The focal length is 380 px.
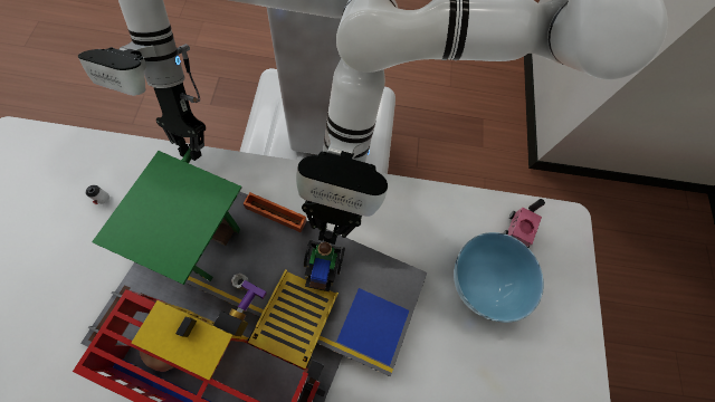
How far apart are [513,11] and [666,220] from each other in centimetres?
176.2

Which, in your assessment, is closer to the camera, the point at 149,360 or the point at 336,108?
the point at 336,108

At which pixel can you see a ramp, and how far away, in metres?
(299, 309), 0.612 metres

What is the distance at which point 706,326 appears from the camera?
4.832 ft

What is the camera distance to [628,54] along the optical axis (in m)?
0.310

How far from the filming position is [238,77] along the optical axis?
67.45 inches

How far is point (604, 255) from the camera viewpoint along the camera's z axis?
5.073ft

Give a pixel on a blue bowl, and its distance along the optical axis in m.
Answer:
(491, 262), 0.713 m

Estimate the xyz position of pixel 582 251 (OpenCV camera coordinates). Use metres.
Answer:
(0.440, 0.099, 0.746)

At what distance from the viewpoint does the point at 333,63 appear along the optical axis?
2.631 ft

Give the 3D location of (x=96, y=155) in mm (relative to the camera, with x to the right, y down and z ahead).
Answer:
(-503, -87, 736)

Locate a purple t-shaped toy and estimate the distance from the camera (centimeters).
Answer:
(250, 293), 54.0 centimeters

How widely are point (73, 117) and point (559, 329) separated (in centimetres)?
186.4

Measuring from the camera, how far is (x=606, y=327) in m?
1.439

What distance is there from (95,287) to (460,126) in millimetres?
1481

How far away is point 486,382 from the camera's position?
25.42 inches

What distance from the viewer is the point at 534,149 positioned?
163.6 centimetres

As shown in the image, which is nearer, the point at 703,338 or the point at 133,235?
the point at 133,235

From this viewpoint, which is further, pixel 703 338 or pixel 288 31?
pixel 703 338

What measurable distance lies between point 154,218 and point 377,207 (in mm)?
319
